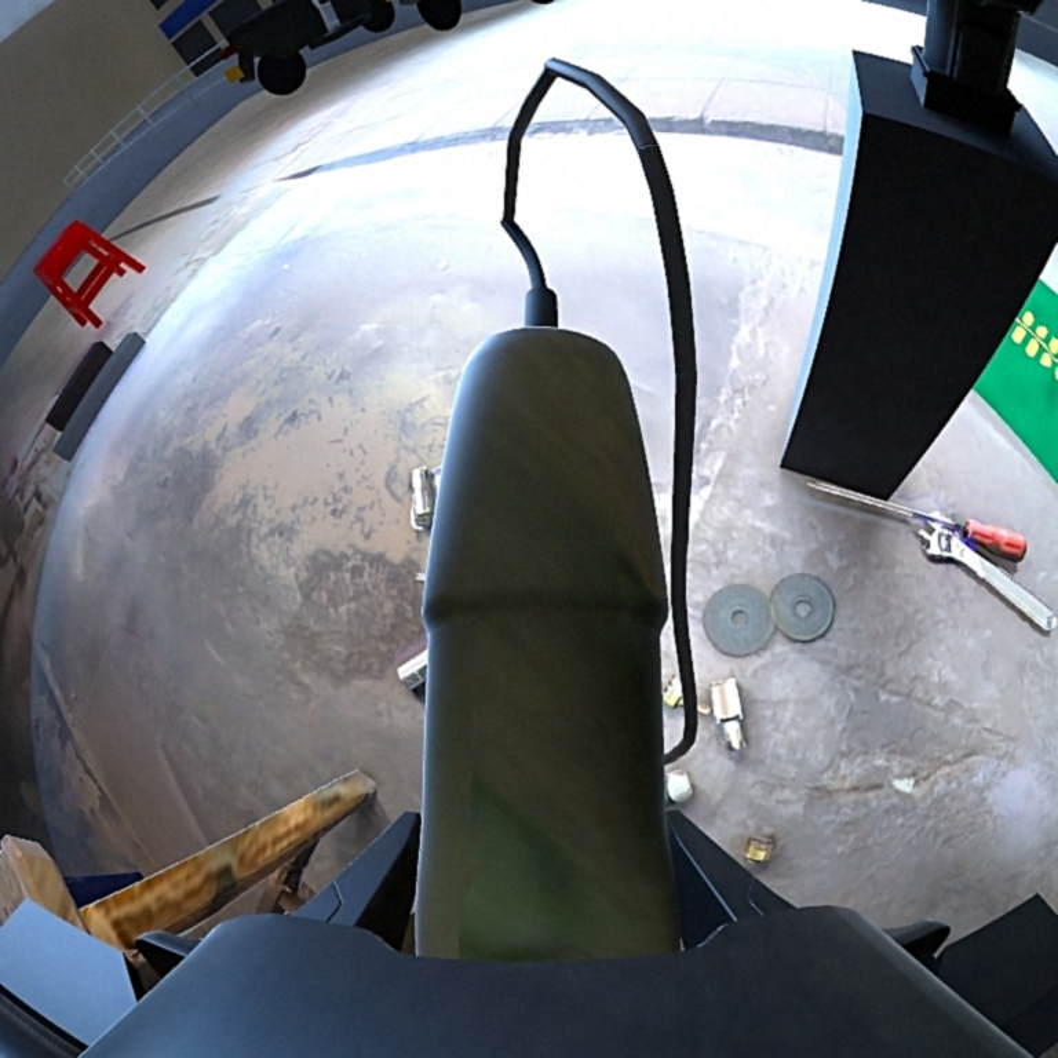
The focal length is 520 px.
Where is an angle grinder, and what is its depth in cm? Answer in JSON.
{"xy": [572, 498], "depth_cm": 11.7}
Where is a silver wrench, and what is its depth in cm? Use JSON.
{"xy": [1009, 588], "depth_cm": 40.6}
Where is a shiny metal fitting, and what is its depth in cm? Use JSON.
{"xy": [723, 701], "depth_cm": 45.9}
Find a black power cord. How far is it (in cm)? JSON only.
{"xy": [681, 460], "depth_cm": 13.2}
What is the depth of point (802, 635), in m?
0.481
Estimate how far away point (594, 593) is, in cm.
10.8
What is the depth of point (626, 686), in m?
0.104
